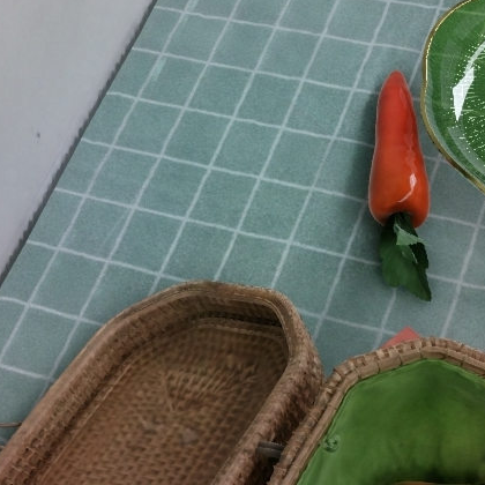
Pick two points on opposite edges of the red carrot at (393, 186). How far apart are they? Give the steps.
Physical size: about 4.1 cm
Opposite edges: (368, 187), (429, 185)
Size in pixels = sqrt((429 - 368)^2 + (187 - 185)^2) = 61 px
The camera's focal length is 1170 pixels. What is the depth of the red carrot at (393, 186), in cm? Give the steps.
Depth = focal length * physical size / size in pixels = 1170 * 4.1 / 61 = 78.6 cm
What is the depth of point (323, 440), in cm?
58.2
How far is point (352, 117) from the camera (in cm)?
85.7
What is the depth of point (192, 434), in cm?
66.9
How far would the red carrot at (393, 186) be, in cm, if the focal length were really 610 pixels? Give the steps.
Depth = focal length * physical size / size in pixels = 610 * 4.1 / 61 = 41.0 cm
